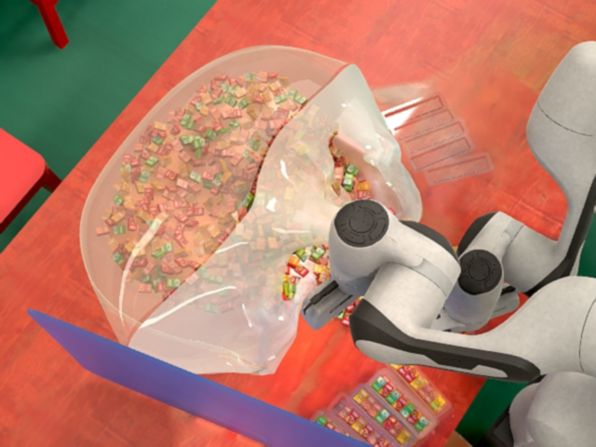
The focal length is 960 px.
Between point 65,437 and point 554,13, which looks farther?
point 554,13

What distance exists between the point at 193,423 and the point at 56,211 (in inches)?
20.34

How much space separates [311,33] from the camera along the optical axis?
2054mm

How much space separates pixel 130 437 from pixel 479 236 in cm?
73.4

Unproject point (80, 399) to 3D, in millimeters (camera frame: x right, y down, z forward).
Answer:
(-403, 327, 1775)

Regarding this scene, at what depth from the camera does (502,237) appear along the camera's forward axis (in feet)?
4.933

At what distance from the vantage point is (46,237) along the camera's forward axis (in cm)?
190.1

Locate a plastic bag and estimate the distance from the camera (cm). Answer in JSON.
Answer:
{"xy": [216, 151], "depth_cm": 178.5}

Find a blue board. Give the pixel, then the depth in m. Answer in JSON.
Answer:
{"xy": [203, 399], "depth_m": 1.543}

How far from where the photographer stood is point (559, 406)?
1339mm

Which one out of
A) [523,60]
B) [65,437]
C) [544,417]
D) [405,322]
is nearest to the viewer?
[405,322]

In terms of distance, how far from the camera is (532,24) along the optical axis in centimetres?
203.7

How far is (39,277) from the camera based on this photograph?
1870 millimetres

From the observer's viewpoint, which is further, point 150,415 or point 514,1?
point 514,1

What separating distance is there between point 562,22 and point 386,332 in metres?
1.113

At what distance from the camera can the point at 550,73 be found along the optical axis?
1.991 metres

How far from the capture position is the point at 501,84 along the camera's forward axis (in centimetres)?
198.6

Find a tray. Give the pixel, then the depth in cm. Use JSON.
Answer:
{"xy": [400, 389], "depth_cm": 170.6}

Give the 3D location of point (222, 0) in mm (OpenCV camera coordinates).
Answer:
(-166, -489, 2095)

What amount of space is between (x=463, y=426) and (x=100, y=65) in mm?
1470
